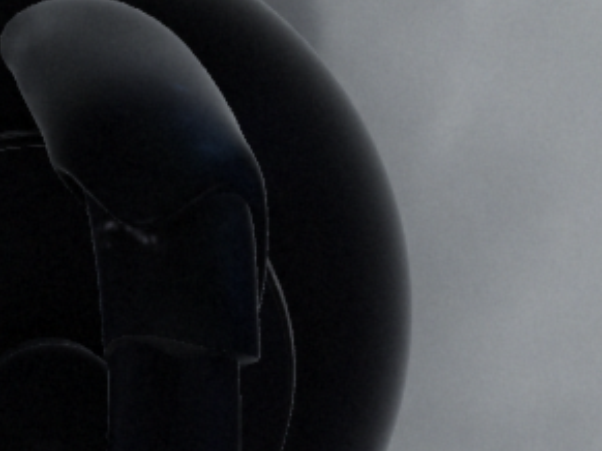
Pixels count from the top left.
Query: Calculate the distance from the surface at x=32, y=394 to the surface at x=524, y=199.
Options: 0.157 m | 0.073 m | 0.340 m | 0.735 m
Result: 0.157 m
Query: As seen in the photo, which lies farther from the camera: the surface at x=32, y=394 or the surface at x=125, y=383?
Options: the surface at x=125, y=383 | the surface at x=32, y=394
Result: the surface at x=32, y=394
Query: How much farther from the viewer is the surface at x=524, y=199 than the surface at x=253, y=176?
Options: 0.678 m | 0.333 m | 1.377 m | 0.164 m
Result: 0.164 m
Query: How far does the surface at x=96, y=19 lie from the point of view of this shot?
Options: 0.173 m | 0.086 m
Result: 0.173 m
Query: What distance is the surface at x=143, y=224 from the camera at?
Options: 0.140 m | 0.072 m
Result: 0.140 m
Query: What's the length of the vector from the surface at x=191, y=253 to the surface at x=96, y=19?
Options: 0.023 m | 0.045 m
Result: 0.045 m
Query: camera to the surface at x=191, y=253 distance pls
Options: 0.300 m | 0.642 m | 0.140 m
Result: 0.140 m
